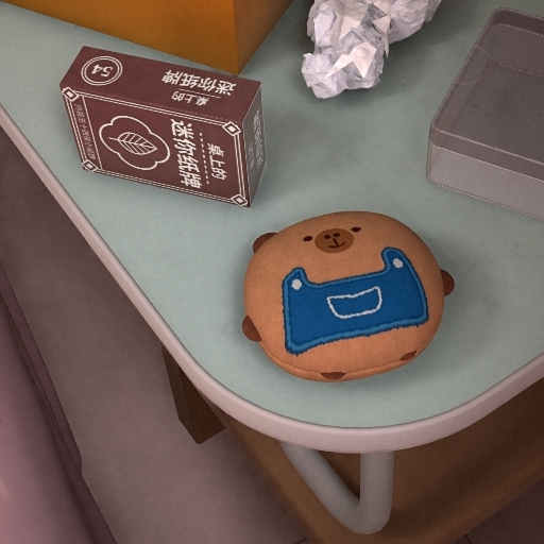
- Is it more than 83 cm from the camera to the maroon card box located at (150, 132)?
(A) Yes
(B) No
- (B)
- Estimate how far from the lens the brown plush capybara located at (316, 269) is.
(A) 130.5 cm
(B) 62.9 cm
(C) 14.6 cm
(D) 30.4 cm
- (D)
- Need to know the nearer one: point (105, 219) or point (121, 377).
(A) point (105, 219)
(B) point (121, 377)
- (A)
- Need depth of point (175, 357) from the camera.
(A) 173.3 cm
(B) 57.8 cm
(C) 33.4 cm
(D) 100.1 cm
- (C)
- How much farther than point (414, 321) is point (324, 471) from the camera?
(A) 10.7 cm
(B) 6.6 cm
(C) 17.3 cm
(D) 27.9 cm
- (D)
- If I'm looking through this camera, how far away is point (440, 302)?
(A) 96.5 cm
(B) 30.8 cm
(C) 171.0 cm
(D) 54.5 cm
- (B)
